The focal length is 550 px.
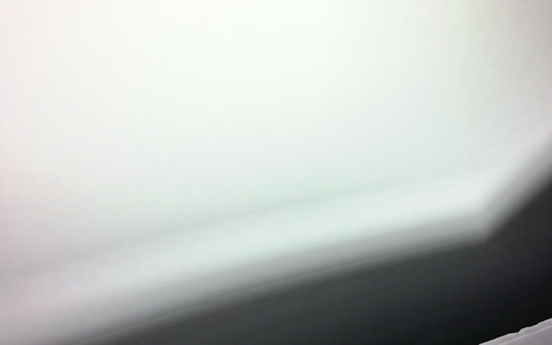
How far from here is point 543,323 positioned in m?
0.270

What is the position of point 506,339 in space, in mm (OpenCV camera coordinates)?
(110, 80, 262)

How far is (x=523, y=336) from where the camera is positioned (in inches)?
9.79

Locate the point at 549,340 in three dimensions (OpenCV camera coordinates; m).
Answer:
(0.123, 0.076, 0.246)

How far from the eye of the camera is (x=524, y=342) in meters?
0.246

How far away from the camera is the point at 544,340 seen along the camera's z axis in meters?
0.247

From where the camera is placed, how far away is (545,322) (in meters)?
0.270

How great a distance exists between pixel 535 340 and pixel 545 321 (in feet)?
0.099

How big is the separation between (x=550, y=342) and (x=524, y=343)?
0.012 metres

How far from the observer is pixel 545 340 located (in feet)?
0.808

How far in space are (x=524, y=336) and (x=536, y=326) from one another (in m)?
0.026

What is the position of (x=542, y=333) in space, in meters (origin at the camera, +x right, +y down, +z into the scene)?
(0.121, 0.073, 0.250)

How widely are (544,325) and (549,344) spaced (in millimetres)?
26

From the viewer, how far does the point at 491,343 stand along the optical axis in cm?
26.0

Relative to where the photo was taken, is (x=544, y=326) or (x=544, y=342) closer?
(x=544, y=342)

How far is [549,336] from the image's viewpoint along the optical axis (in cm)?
24.8

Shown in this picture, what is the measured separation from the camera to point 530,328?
10.55 inches

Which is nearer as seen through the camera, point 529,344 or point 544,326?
point 529,344
